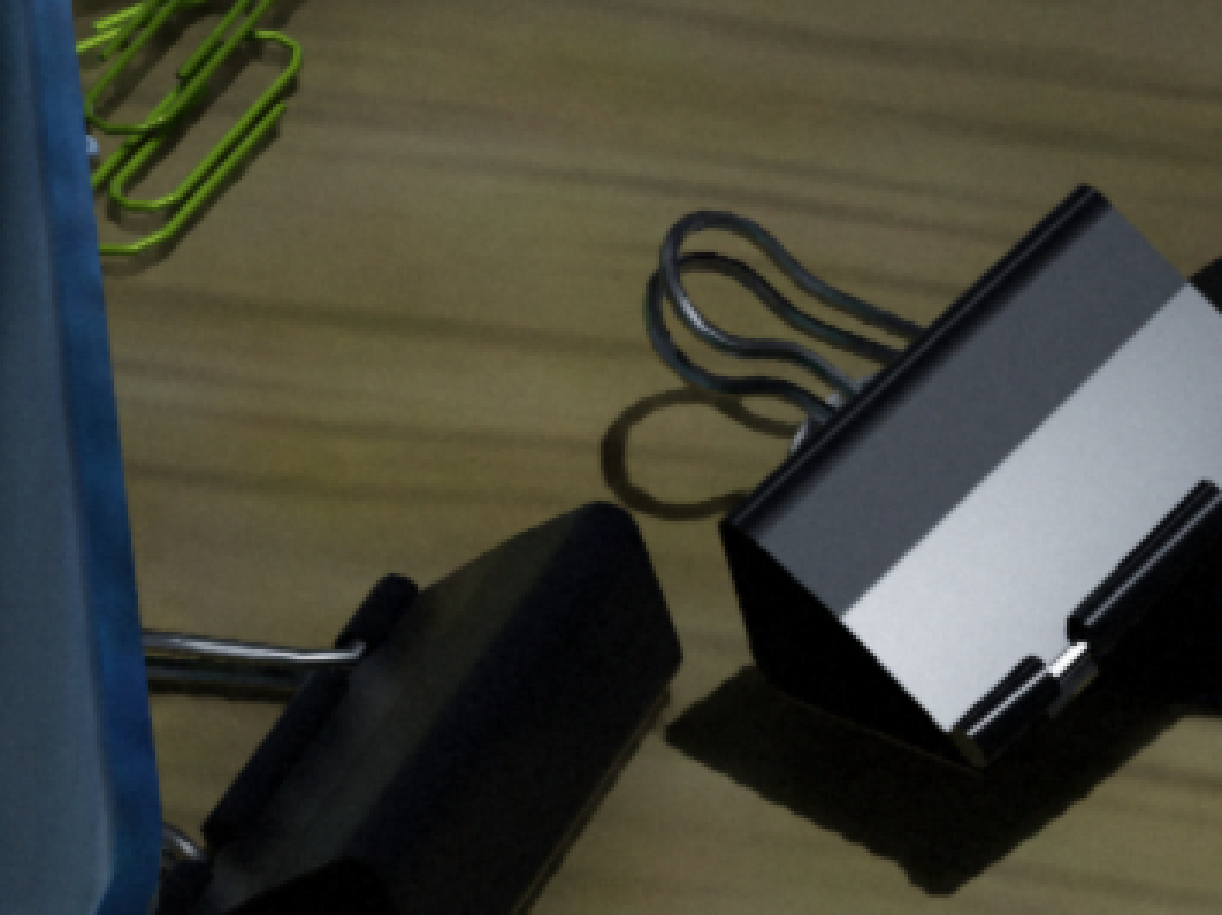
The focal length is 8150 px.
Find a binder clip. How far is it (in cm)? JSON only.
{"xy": [964, 605], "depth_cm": 53.0}
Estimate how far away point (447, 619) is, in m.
0.541
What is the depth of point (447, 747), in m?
0.520
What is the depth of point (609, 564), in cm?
53.9
